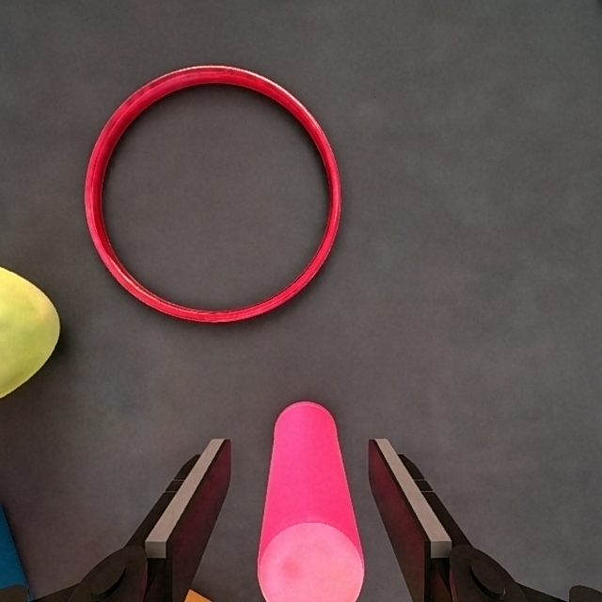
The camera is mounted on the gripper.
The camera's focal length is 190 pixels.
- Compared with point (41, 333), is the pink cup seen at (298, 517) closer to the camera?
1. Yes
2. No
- 1
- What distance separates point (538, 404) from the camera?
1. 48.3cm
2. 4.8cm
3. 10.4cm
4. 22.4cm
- 3
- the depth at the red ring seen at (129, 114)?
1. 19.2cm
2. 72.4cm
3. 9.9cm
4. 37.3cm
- 3
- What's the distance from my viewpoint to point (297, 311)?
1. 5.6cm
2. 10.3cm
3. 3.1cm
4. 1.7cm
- 2
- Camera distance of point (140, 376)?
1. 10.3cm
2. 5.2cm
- 1
